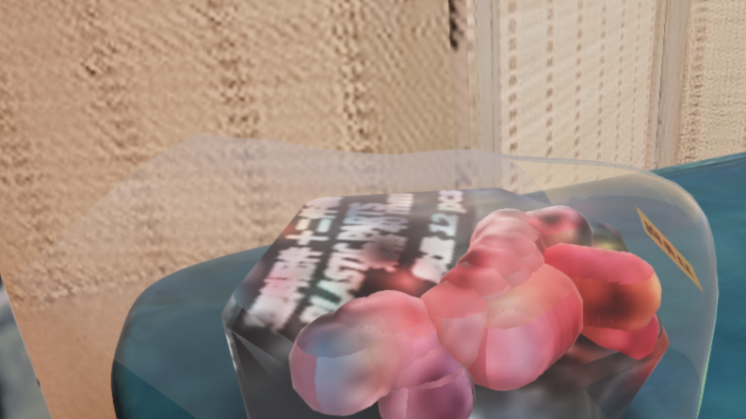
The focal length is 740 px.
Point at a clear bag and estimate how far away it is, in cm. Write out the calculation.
Location: (404, 331)
Edge pixels: (38, 301), (711, 339)
Span in the image = sqrt((711 - 38)**2 + (339 - 301)**2) = 674 px
True span ~ 14.0 cm
Depth = focal length * true span / span in the image = 740 * 14.0 / 674 = 15.4 cm
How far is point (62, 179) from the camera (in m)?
0.483
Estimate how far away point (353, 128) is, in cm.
42.4
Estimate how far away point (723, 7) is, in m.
0.820
